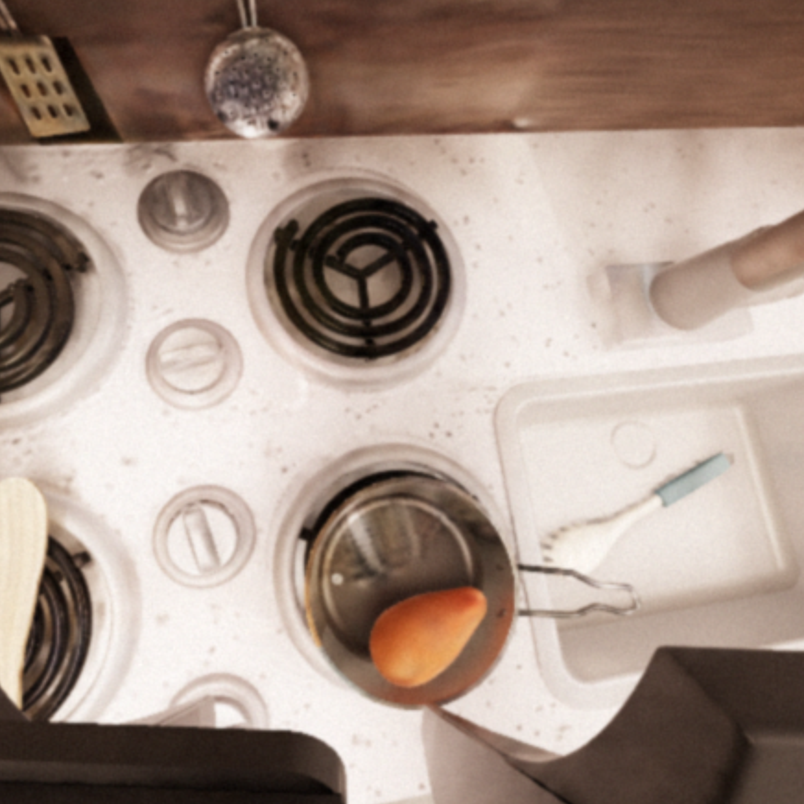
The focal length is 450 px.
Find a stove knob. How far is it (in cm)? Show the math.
Position in the image: (168, 207)
Opposite edges: (157, 180), (204, 228)
Size in pixels = √((204 - 157)² + (228 - 180)²) = 67 px
True size ≈ 3.8 cm
Distance = focal length × true size / size in pixels = 450 × 3.8 / 67 = 25.5 cm
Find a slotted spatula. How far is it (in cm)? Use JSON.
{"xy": [70, 124], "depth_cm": 23.1}
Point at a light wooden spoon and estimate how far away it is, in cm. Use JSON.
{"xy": [15, 508], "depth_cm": 21.2}
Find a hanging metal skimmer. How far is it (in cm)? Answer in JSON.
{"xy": [231, 61], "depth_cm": 22.1}
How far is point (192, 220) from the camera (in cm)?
25.5
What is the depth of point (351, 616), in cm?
22.1
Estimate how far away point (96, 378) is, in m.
0.244
